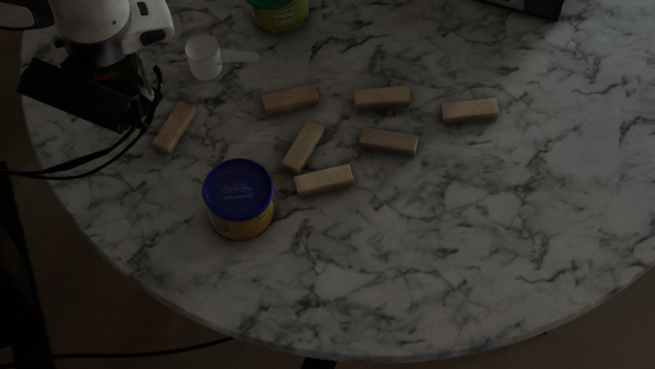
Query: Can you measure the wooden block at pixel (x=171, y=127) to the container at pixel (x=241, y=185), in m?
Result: 0.17 m.
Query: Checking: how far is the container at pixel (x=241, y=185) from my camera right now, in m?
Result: 1.33 m.
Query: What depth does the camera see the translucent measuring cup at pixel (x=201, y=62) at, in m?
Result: 1.45 m.
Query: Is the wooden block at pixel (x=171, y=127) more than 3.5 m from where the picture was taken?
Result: No.
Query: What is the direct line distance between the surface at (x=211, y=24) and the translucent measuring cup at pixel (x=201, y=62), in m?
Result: 0.11 m.
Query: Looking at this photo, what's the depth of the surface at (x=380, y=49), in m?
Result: 1.51 m.
